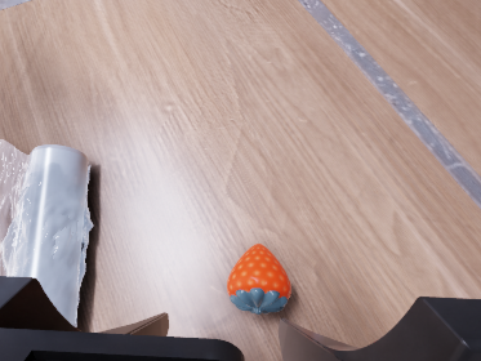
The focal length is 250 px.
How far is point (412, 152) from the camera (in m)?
0.248
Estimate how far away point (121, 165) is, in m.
0.248
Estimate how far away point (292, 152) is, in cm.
25.0
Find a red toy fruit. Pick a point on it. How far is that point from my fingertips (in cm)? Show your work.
Where the fingertips would meet: at (223, 321), depth ≈ 14.8 cm
Red toy fruit: at (263, 273), depth ≈ 17.1 cm
Ahead = object depth − fingertip depth = 17.1 − 14.8 = 2.3 cm
Right of the fingertips ≈ 2.7 cm
Down from the fingertips ≈ -2.0 cm
Straight-line distance = √(ahead² + right² + down²) = √(2.3² + 2.7² + (-2.0)²) = 4.1 cm
